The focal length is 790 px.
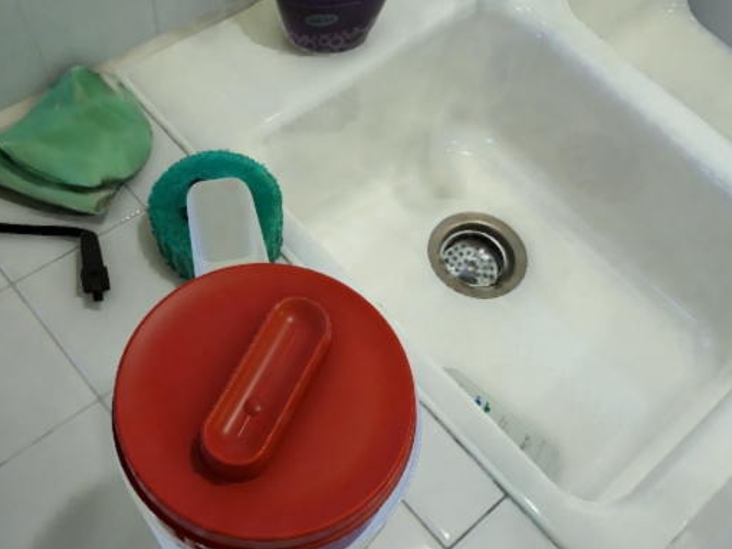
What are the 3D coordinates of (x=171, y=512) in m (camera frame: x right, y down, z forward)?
(-0.069, 0.085, 0.276)

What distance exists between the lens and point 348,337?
12.73 inches

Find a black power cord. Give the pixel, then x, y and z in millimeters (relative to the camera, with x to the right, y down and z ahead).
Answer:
(89, 252), at (-193, -15, 551)

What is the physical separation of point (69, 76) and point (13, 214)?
0.401 feet

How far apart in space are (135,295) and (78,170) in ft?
0.332

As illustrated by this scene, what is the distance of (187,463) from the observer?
28.7cm

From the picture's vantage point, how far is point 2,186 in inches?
22.75

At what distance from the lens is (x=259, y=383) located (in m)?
0.296

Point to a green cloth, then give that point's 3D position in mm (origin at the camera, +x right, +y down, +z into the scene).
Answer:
(48, 144), at (-235, -96, 588)

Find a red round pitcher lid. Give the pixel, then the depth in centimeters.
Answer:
(222, 446), 28.0 centimeters

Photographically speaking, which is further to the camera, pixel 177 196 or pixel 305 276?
pixel 177 196

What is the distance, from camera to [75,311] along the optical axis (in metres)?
0.551

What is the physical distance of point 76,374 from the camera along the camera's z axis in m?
0.528

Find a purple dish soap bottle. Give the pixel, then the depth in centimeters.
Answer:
(330, 12), 66.2 centimeters

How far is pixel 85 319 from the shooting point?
0.549 m

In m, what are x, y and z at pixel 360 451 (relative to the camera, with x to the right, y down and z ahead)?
(-0.002, 0.068, 0.298)

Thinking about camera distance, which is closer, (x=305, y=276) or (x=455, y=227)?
(x=305, y=276)

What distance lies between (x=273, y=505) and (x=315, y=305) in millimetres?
79

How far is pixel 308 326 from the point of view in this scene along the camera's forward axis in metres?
0.311

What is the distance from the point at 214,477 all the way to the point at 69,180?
0.355 meters

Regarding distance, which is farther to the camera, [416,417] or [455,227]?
[455,227]
